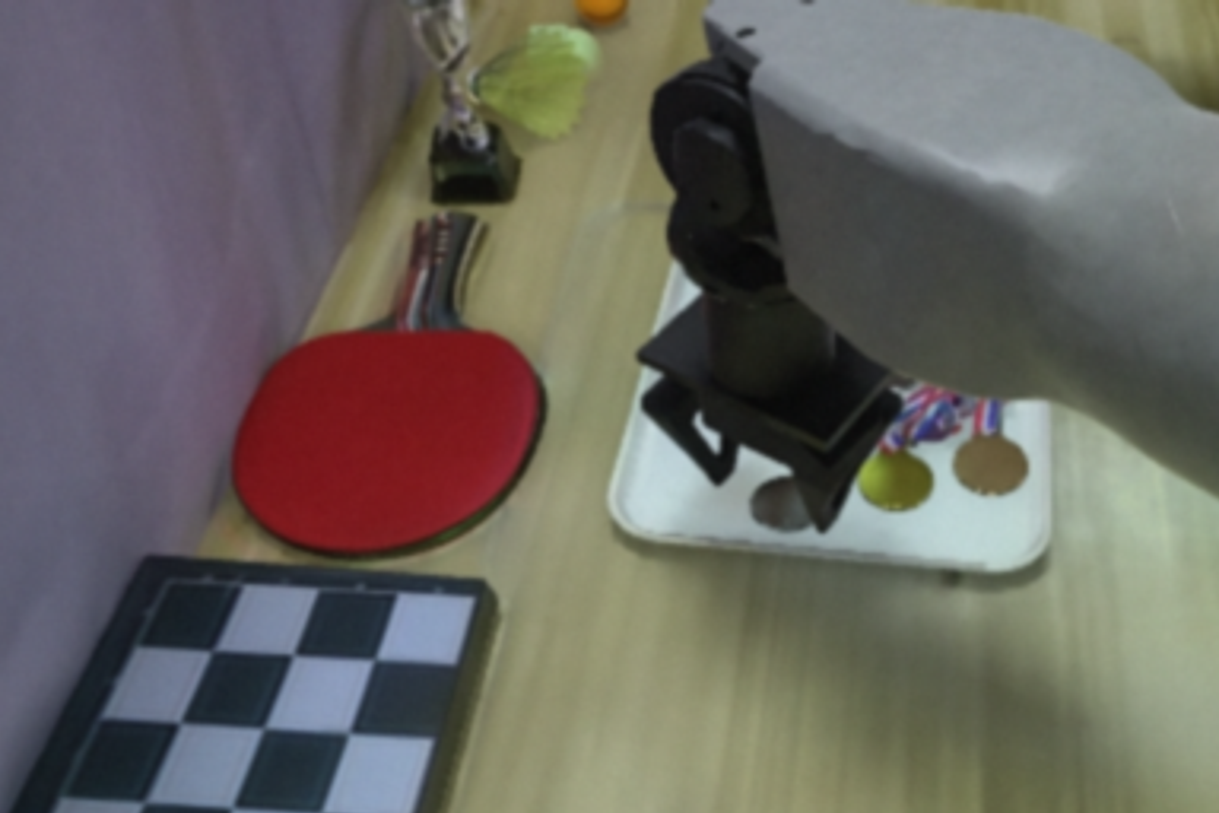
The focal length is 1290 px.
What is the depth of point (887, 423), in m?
0.59
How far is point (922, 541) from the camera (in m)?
0.65
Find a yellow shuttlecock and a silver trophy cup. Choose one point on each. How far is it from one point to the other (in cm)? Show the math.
Yellow shuttlecock: pixel (531, 90), depth ≈ 93.4 cm
Silver trophy cup: pixel (480, 173), depth ≈ 84.5 cm
Offset across the image ≈ 8.1 cm
Depth offset = 93.4 - 84.5 = 8.9 cm
Straight-line distance = √(offset across the image² + depth offset²) = √(8.1² + 8.9²) = 12.0 cm
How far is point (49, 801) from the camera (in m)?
0.53
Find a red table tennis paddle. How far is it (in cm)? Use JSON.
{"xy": [363, 465], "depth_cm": 68.7}
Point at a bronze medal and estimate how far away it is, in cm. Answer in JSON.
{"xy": [985, 462], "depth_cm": 68.1}
